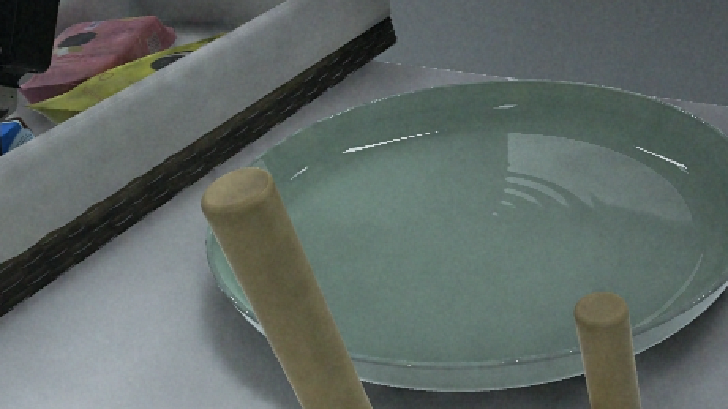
* **the surface at (x=105, y=202) distance from viewpoint (cm):** 32.7
* **the surface at (x=654, y=220) distance to camera (cm):** 27.8
* **less depth (the surface at (x=185, y=333) vs the surface at (x=289, y=76)):** surface at (x=185, y=333)
* **camera range to the surface at (x=286, y=258) (cm):** 9.8
* **distance from camera to the surface at (x=608, y=316) (cm):** 14.4
* **camera depth of the surface at (x=310, y=18) (cm):** 41.2
